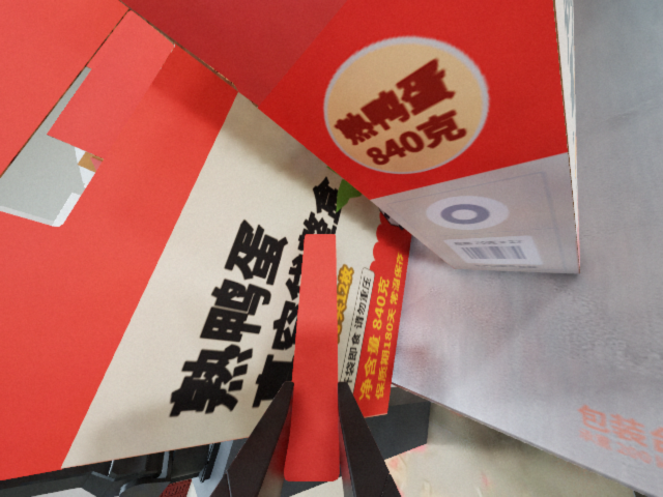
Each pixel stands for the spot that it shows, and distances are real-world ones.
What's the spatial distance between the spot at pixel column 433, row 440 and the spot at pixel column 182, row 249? 1.087 m.
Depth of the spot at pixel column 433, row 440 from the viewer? 0.816 m.
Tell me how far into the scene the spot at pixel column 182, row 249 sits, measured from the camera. 0.114 m.
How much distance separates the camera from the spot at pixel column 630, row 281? 0.146 m.
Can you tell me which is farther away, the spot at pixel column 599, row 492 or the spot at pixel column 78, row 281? The spot at pixel column 599, row 492.
